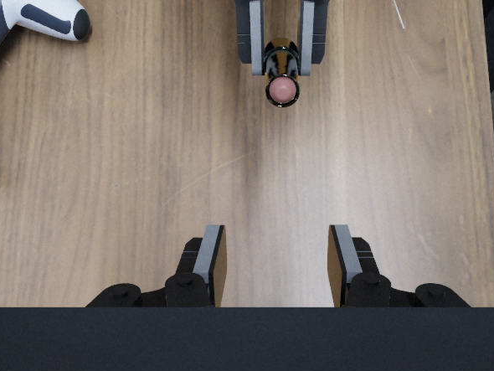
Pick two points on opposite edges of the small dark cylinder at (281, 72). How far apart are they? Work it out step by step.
Physical span ≈ 1.5 cm
Opposite edges: (265, 72), (298, 72)
Apparent span = 298 − 265 = 33 px
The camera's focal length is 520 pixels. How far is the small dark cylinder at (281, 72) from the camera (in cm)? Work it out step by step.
Depth = focal length × physical span ÷ apparent span = 520 × 1.5 ÷ 33 = 23.6 cm
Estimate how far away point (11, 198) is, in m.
0.367
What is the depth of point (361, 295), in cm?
15.3
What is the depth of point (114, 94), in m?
0.386
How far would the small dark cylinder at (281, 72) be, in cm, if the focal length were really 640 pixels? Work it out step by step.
Depth = focal length × physical span ÷ apparent span = 640 × 1.5 ÷ 33 = 29.1 cm
